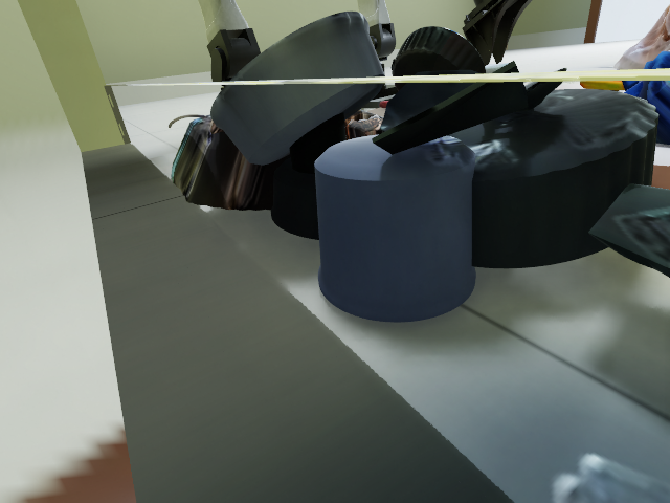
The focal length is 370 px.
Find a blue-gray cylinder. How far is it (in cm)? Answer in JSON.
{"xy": [414, 201], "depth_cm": 16.7}
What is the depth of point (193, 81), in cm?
222.6
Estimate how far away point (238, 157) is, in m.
0.305
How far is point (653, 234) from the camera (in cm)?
13.8
